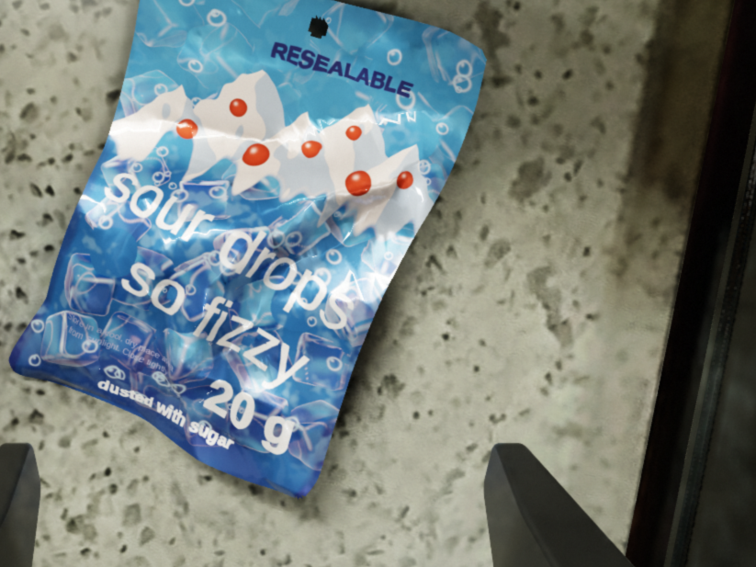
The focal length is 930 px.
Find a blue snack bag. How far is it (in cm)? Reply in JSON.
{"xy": [218, 151], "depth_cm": 22.7}
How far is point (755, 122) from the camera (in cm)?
22.5
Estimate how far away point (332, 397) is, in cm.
22.4
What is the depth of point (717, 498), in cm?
21.4
